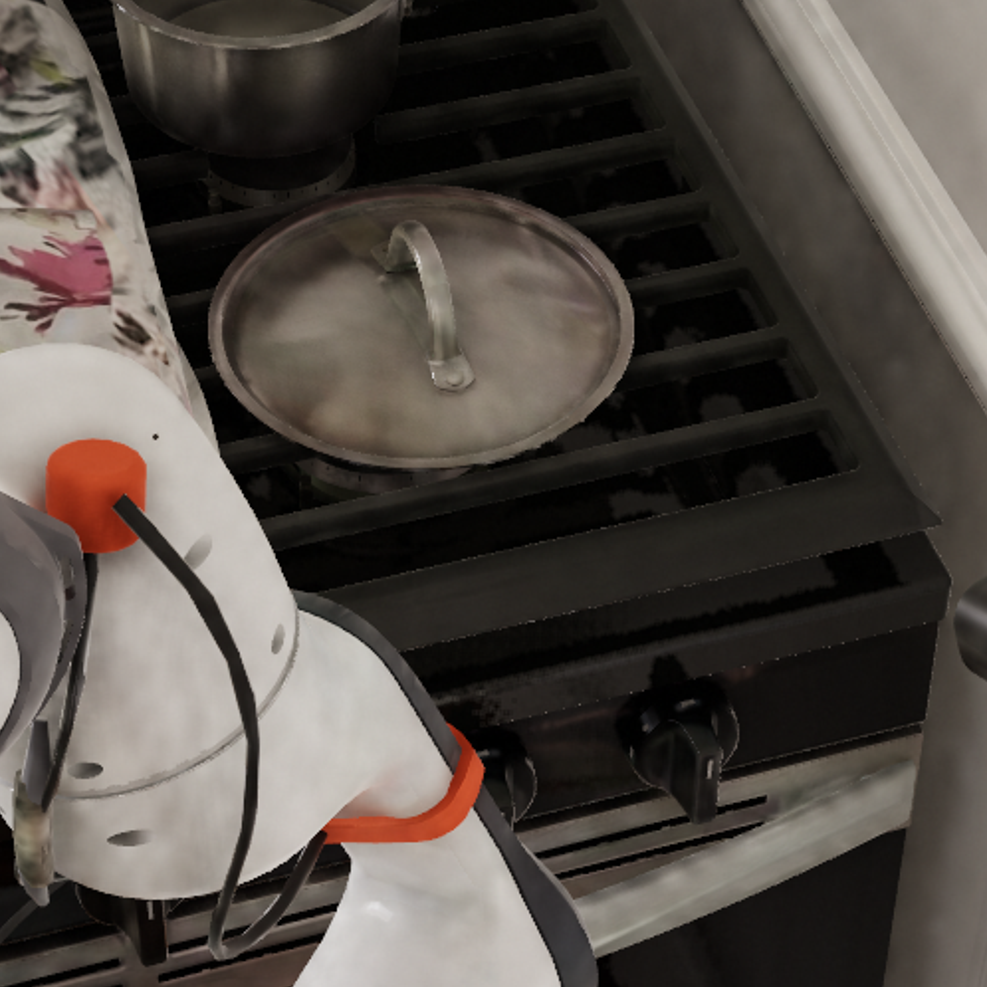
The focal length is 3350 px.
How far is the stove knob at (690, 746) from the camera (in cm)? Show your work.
Real span ≈ 5.1 cm
Endpoints: (656, 786), (729, 703)
Apparent span = √((729 − 656)² + (786 − 703)²) = 111 px
Depth = focal length × real span / apparent span = 3350 × 5.1 / 111 = 153.9 cm
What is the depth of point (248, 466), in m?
1.48
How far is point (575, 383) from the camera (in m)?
1.50
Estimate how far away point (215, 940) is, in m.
1.04
